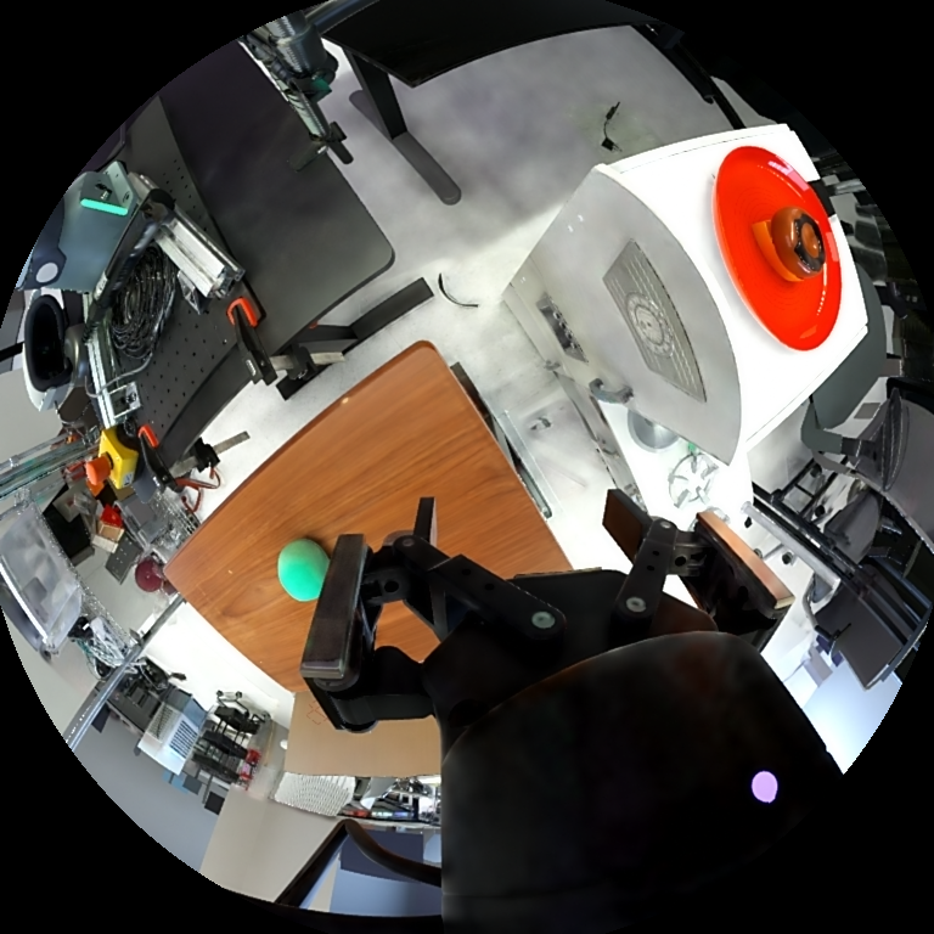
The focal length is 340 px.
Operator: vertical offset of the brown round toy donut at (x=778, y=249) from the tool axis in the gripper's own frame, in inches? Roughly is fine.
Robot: 7 inches up.
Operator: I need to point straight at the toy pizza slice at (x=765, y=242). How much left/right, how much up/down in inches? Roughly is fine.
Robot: 8 inches to the right / 8 inches up.
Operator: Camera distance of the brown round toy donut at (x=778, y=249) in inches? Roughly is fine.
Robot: 5 inches.
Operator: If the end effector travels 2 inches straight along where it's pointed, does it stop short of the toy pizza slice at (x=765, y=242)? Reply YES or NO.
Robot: NO.
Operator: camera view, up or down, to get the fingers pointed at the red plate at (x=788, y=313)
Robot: Up.
